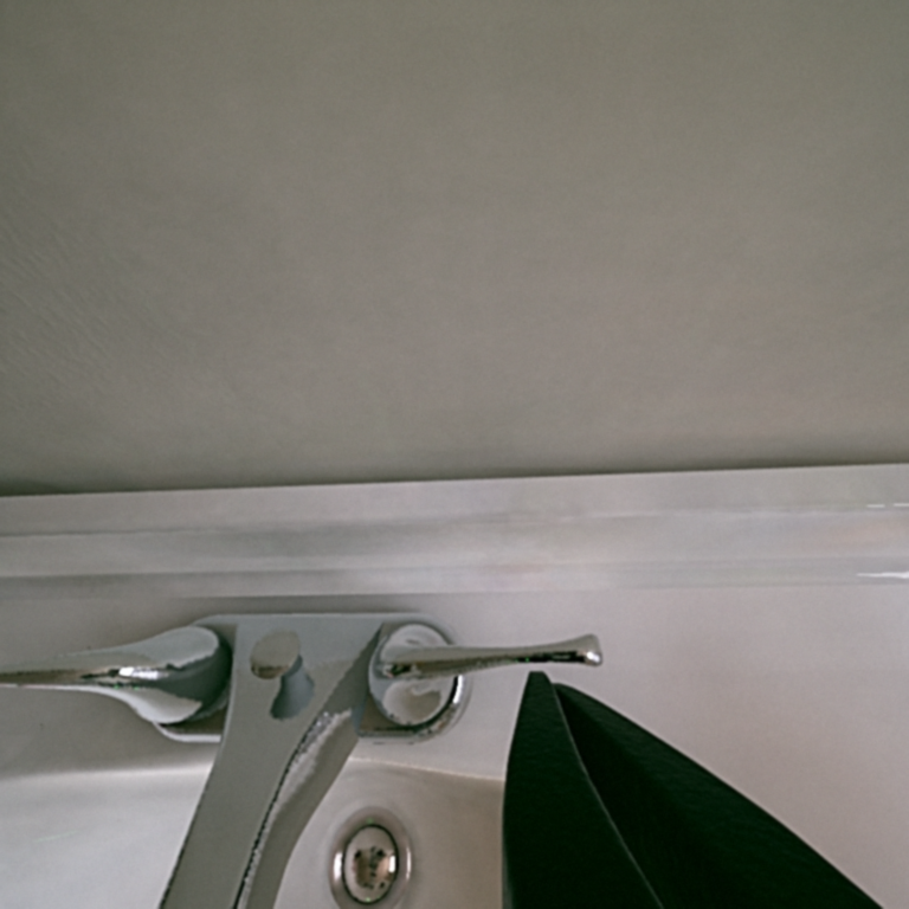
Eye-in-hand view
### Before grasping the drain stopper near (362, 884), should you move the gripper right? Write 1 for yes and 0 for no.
0

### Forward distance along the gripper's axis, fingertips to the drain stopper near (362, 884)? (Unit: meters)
Around 0.138 meters.

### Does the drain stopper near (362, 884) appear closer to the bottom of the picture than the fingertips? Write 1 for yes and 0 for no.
1.

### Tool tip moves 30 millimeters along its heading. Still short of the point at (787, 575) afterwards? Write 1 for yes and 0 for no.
1

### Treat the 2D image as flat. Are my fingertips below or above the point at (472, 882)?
Above.

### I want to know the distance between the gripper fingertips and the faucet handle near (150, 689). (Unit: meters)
Around 0.142 meters.

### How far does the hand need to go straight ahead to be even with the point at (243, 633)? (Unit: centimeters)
Around 4.9 centimeters.

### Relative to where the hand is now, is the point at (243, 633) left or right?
Left.

